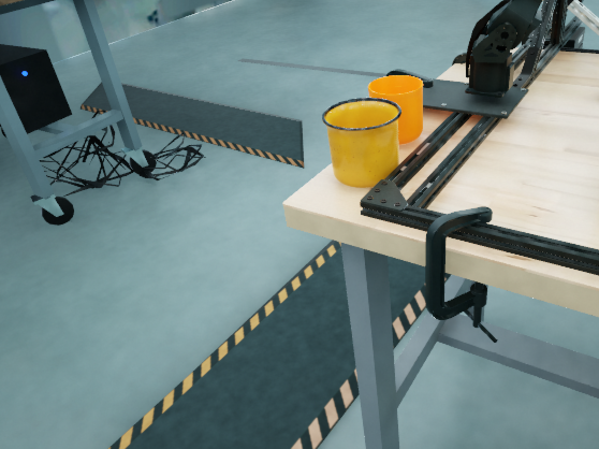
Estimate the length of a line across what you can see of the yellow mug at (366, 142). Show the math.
Actual size ≈ 9.7 cm
Edges: (328, 142), (398, 142)
Size in pixels = 398 - 328 = 70 px
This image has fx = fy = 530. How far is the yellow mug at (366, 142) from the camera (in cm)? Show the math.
Depth = focal length * actual size / size in pixels = 530 * 9.7 / 70 = 73.4 cm
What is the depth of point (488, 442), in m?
1.314
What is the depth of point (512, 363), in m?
1.153
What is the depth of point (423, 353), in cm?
116.0
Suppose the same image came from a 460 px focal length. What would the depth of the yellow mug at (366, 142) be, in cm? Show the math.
Depth = focal length * actual size / size in pixels = 460 * 9.7 / 70 = 63.7 cm
